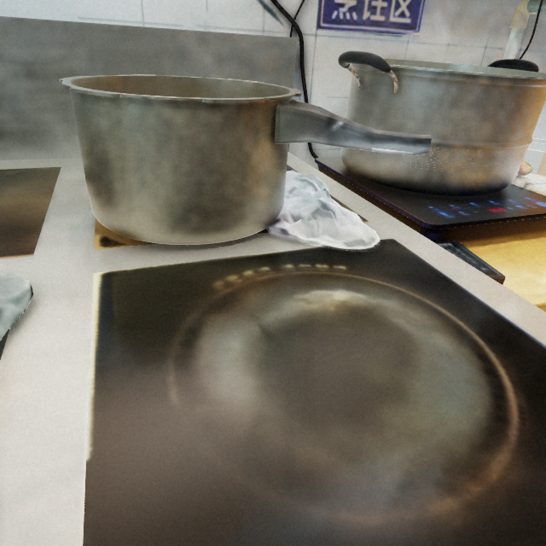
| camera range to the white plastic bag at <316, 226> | 0.431 m |
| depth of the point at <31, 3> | 0.563 m |
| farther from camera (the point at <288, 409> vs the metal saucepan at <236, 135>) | the metal saucepan at <236, 135> |
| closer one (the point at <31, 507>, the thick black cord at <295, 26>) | the point at <31, 507> |
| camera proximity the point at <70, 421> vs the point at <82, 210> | the point at <70, 421> |
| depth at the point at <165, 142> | 0.334 m |
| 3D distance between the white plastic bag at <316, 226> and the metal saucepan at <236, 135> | 0.134 m |
